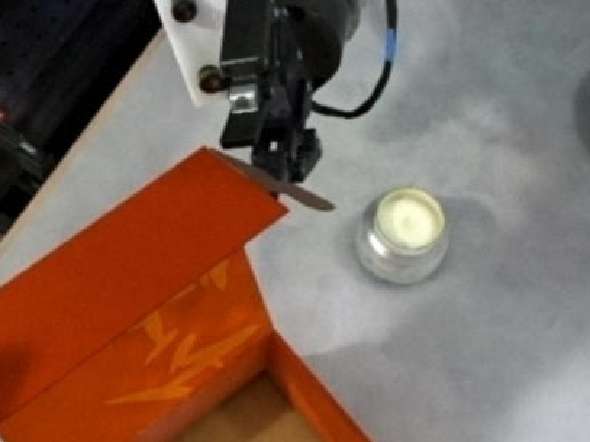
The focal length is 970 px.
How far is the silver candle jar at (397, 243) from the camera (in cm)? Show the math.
Actual size ≈ 8.8 cm
Endpoints: (380, 279), (424, 191)
Size in pixels = √((424 - 380)² + (279 - 191)²) = 98 px
Distance = focal length · actual size / size in pixels = 970 · 8.8 / 98 = 87.1 cm
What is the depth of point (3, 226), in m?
1.473
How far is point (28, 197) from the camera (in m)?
1.121
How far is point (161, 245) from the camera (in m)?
0.568
